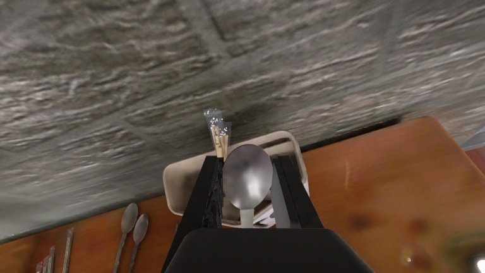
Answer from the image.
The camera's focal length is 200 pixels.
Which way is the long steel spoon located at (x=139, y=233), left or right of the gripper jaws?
Left, as far as I can tell.
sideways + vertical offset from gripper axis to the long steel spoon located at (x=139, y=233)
Shift 21.2 centimetres left and 27.6 centimetres down.
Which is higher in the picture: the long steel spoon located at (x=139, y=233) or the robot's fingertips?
In the picture, the robot's fingertips appear higher than the long steel spoon located at (x=139, y=233).
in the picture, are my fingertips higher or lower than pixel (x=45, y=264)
In the picture, the fingertips appear higher than pixel (x=45, y=264).
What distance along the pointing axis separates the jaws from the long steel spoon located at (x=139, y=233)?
Roughly 18.6 centimetres ahead of the tips.
